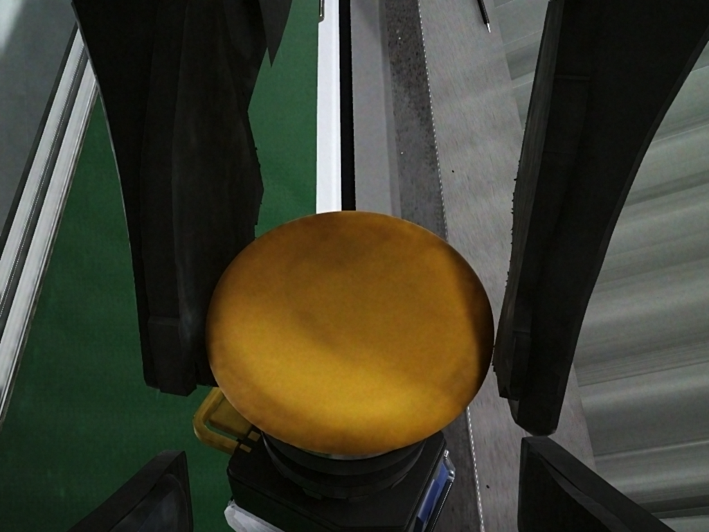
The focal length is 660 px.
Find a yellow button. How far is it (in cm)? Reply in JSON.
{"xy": [367, 395], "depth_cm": 7.4}
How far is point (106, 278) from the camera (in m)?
0.200
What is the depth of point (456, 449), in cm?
41.2
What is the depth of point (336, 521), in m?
0.101
